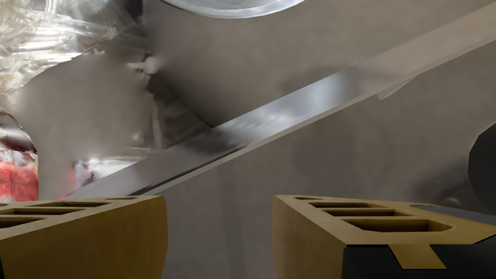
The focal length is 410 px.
I'm the arm. In my wrist camera, how far is point x=29, y=9 above or below where I'm pointing?
Options: 4.6 cm down | 4.6 cm up
-> 4.6 cm up
How far must the fingertips go to be at point x=34, y=28?
Options: 22.0 cm | 12.9 cm | 37.7 cm
-> 37.7 cm
Should the end effector go left or right so it's aligned with point x=43, y=66?
Options: right | left
-> left
